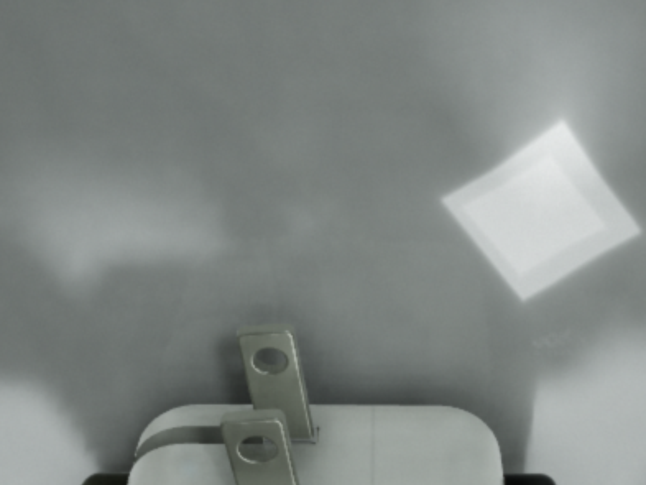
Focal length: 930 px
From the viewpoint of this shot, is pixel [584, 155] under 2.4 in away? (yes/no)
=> no
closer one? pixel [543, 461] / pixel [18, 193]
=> pixel [18, 193]
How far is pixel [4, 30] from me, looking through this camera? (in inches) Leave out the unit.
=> 3.7
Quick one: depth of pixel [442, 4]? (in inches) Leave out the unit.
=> 3.5
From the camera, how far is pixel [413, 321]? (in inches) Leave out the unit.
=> 4.4
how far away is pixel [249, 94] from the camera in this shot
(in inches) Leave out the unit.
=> 3.8
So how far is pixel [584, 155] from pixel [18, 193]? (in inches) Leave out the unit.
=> 2.4
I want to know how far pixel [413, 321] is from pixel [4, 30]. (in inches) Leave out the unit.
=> 2.1
